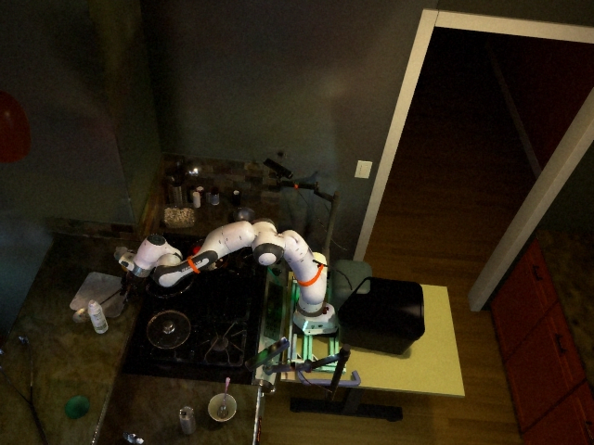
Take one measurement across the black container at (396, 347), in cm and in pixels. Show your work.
Actual size: about 34.0 cm
Opposite edges: (338, 331), (410, 347)
Size in the image = sqrt((410 - 338)^2 + (347 - 331)^2) = 74 px
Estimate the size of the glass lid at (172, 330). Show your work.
Actual size: about 19.1 cm
Opposite edges: (146, 330), (190, 330)
Size in the image = 190 - 146 = 44 px
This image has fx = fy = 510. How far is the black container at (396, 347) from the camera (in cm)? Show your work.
Distance from the camera = focal length * actual size / size in the image = 510 * 34.0 / 74 = 234.3 cm
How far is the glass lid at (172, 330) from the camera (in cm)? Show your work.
Distance from the camera = focal length * actual size / size in the image = 510 * 19.1 / 44 = 221.4 cm
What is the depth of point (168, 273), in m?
1.940
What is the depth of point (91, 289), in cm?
222.1
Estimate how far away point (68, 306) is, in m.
2.167
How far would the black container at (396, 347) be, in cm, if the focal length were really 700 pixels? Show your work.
Distance from the camera = focal length * actual size / size in the image = 700 * 34.0 / 74 = 321.6 cm
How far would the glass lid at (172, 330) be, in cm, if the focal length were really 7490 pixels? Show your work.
Distance from the camera = focal length * actual size / size in the image = 7490 * 19.1 / 44 = 3251.3 cm
